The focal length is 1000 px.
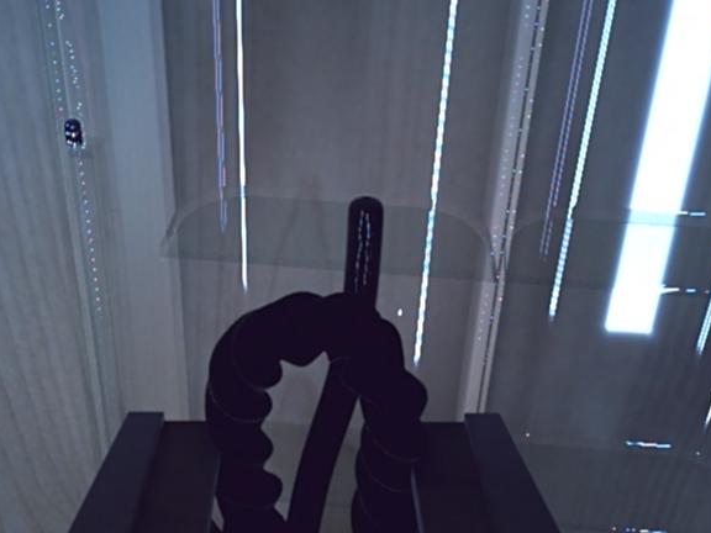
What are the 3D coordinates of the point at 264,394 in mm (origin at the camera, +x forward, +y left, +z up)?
(121, 11, -15)

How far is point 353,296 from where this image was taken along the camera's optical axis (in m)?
0.112

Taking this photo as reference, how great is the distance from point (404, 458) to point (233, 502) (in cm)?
2.4

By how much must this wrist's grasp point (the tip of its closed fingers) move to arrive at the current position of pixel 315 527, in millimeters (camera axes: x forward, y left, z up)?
(1, 0, -4)

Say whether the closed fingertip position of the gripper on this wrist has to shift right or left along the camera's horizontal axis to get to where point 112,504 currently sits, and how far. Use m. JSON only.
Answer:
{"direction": "left", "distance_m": 0.021}

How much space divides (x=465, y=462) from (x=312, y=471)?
2.0 cm

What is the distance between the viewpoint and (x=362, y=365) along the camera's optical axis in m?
0.110

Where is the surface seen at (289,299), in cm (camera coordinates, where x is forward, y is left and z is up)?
(11.2, 0.7, -0.4)

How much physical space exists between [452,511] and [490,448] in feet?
0.042

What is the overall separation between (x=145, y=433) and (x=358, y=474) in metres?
0.027

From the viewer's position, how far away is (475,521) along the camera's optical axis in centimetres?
10.8

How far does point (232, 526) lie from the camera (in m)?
0.127

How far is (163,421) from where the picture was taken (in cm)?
12.6

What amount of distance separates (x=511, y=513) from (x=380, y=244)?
0.108 feet

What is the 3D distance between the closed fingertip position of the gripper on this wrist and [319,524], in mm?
4

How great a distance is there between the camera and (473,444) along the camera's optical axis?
4.77 inches

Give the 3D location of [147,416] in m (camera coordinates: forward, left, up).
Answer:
(0.125, 0.026, -0.019)

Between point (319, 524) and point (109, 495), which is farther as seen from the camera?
point (319, 524)

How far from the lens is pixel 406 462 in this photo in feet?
0.387

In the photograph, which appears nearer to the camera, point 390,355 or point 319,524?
point 390,355

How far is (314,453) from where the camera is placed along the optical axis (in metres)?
0.126

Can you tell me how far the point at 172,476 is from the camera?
11.4cm
